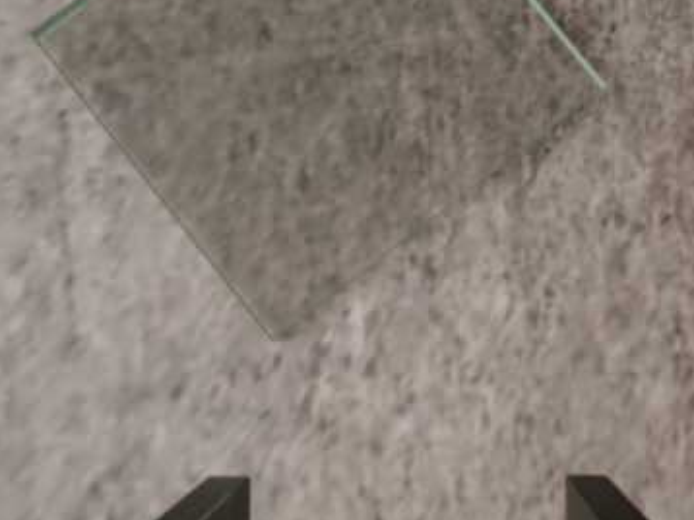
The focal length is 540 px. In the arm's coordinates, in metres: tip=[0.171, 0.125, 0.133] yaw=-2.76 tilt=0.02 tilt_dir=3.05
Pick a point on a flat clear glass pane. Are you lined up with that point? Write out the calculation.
Flat clear glass pane: pixel (355, 70)
Going straight down, the gripper lands at: (414, 406)
Offset right in the picture ~ -0.023 m
Offset up in the picture ~ 0.128 m
Picture right, in the arm's axes = (cos(yaw), sin(yaw)) = (cos(-2.76), sin(-2.76)) = (-0.928, -0.372)
Picture up, in the arm's axes = (-sin(yaw), cos(yaw)) = (0.372, -0.928)
Move = offset right * picture right + offset up * picture up = -0.023 * (-0.928, -0.372) + 0.128 * (0.372, -0.928) = (0.069, -0.110) m
Target = tip + move = (0.171, 0.125) + (0.069, -0.110) = (0.240, 0.015) m
Length of the move = sqrt(0.069**2 + (-0.110)**2) = 0.130 m
Lined up (within 0.02 m)? 0.130 >= 0.02, so no
